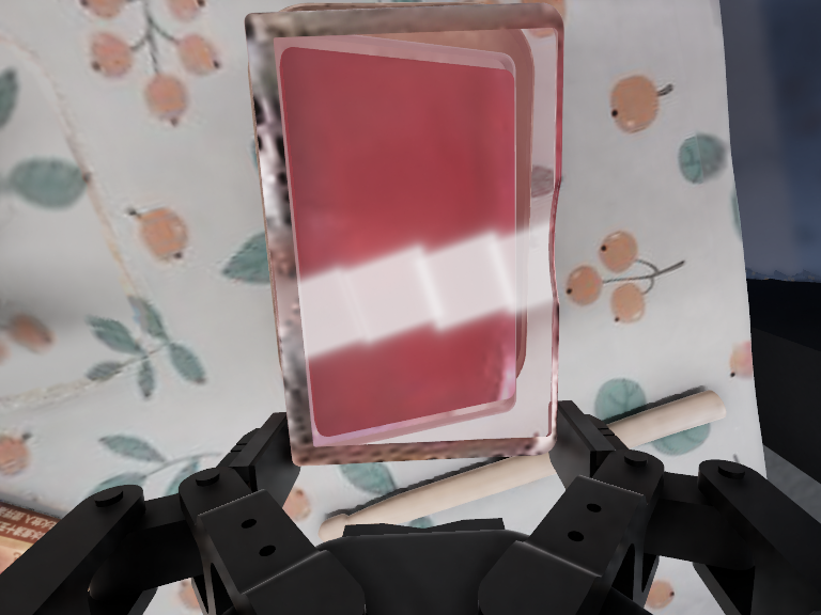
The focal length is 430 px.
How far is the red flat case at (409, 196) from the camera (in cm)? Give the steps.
Actual size ≈ 12.9 cm
Opposite edges: (403, 7), (419, 460)
Size in the image = √((419 - 403)² + (460 - 7)²) = 453 px
Depth = focal length × actual size / size in the image = 430 × 12.9 / 453 = 12.2 cm
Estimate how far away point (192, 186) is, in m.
0.212
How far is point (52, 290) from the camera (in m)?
0.221
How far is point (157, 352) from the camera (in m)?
0.231
